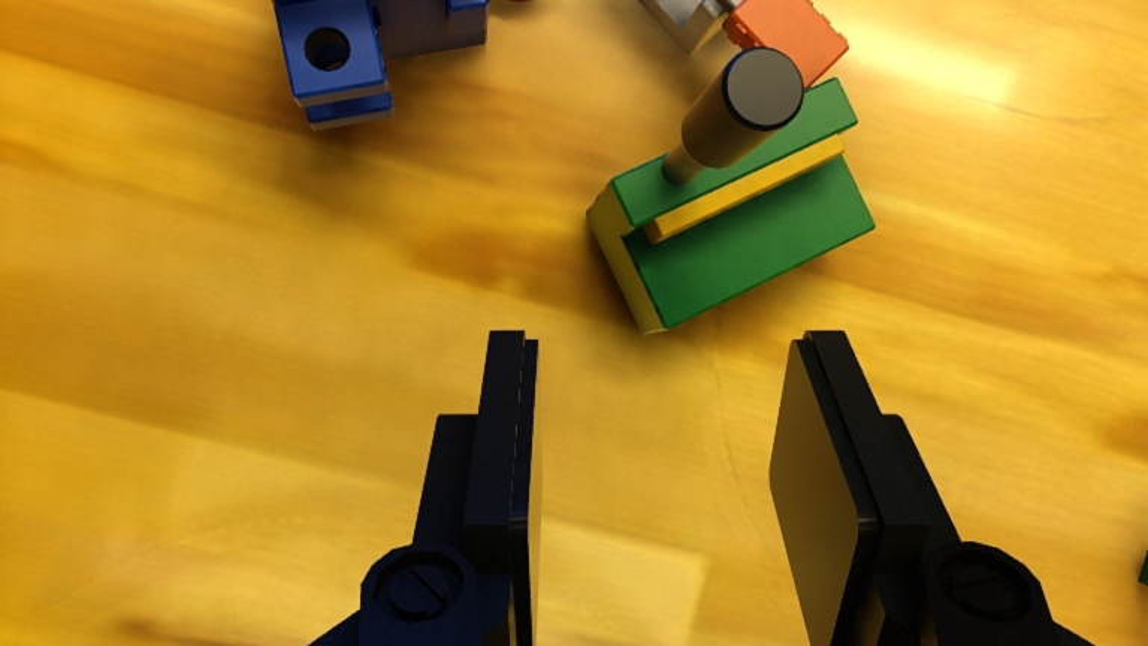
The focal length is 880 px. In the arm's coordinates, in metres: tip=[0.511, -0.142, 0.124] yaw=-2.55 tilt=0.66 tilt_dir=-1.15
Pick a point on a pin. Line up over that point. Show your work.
Pin: at (719, 117)
Spot straight below the gripper: (550, 385)
Gap right in the image ≈ 0.024 m
Gap up in the image ≈ 0.060 m
Image right, in the arm's axes = (cos(yaw), sin(yaw)) = (cos(-2.55), sin(-2.55)) = (-0.830, -0.558)
Image up, in the arm's axes = (-sin(yaw), cos(yaw)) = (0.558, -0.830)
Move = gap right × image right + gap up × image up = 0.024 × (-0.830, -0.558) + 0.060 × (0.558, -0.830) = (0.014, -0.063) m
Target = tip + move = (0.511, -0.142) + (0.014, -0.063) = (0.525, -0.205) m
Length of the move = √(0.014² + (-0.063)²) = 0.065 m
Lined up before moving (within 0.02 m)? 0.065 ≥ 0.02, so no
